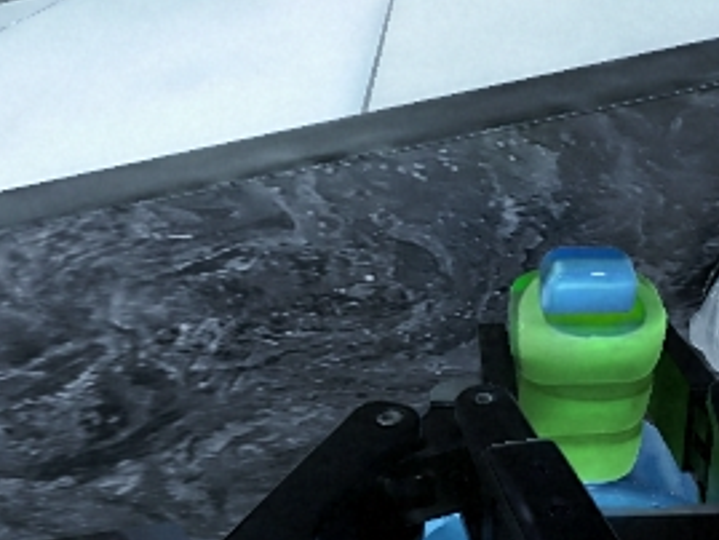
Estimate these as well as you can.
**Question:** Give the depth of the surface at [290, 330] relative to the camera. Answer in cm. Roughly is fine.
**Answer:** 27 cm

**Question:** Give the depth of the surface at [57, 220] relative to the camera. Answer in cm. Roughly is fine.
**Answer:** 25 cm

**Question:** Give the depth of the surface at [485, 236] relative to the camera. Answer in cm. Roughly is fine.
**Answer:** 23 cm

